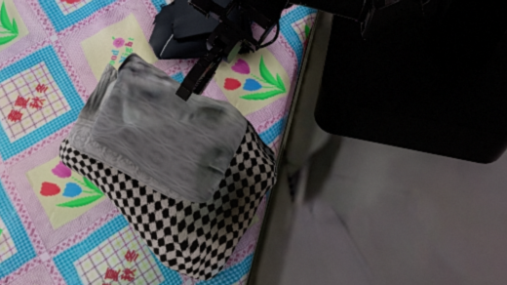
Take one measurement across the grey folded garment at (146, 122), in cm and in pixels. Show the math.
True size ≈ 31.9 cm
Endpoints: (90, 93), (229, 165)
Size in the image = √((229 − 90)² + (165 − 93)²) = 157 px
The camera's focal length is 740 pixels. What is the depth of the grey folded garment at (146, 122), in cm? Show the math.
Distance = focal length × true size / size in the image = 740 × 31.9 / 157 = 150.4 cm
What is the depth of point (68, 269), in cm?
158.6
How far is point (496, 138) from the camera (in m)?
2.179
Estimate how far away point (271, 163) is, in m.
1.635
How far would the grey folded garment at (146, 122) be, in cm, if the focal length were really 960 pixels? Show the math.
Distance = focal length × true size / size in the image = 960 × 31.9 / 157 = 195.1 cm
